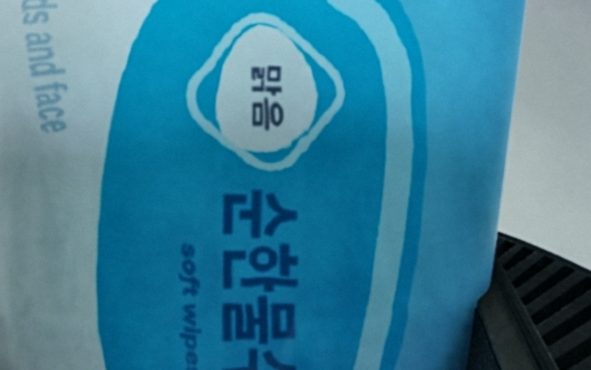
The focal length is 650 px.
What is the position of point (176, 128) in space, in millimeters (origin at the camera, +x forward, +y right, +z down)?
(85, -16, -7)

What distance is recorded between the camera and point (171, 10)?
0.084m

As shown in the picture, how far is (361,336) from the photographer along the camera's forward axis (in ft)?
0.307

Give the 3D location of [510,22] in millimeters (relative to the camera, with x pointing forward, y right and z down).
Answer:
(97, 31, -24)

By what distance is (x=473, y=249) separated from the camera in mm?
99

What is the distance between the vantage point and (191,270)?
0.087 meters

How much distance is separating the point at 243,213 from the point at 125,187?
0.052ft

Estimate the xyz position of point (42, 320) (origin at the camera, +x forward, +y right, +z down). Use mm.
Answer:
(83, -33, 18)

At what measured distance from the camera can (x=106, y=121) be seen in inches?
3.23

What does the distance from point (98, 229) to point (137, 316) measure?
13mm

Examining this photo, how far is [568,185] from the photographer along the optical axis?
0.898ft

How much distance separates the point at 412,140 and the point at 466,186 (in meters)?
0.011

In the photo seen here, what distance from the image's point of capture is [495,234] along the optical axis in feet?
0.339

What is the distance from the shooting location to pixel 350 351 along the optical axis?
0.094 m

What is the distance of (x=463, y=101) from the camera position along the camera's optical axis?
9.5cm

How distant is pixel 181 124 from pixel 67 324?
3.0 cm
